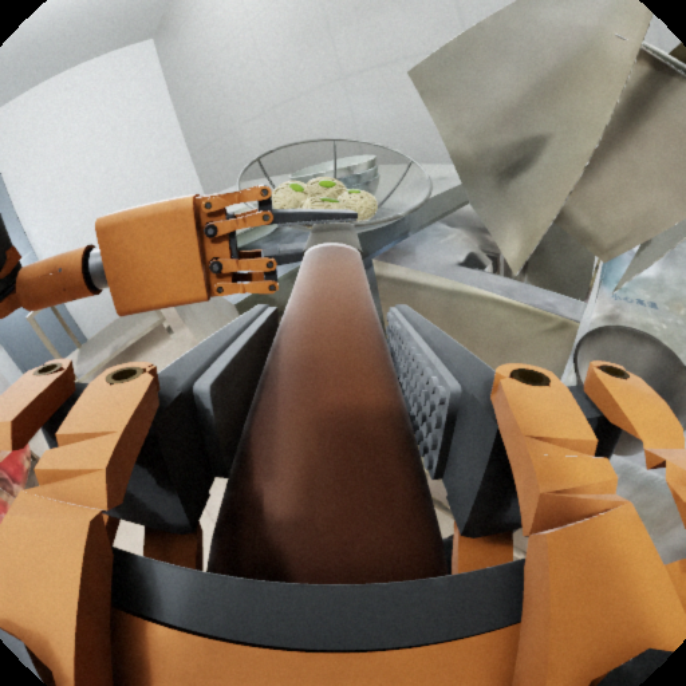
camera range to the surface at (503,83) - 190 mm
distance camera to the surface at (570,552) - 12 mm
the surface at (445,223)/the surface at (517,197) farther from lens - the surface at (445,223)
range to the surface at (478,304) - 289 mm
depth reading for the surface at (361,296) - 115 mm
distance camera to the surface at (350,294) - 114 mm
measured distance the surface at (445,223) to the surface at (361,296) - 375 mm
